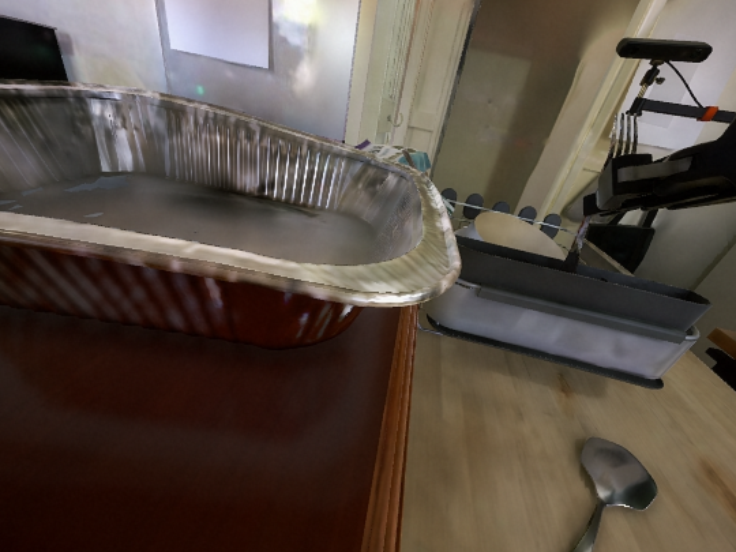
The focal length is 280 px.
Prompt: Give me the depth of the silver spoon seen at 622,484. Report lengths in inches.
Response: 9.8

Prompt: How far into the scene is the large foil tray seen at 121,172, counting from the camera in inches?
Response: 11.3

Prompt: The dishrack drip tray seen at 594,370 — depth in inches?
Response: 12.5

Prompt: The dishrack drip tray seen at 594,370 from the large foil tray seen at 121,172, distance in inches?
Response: 21.5

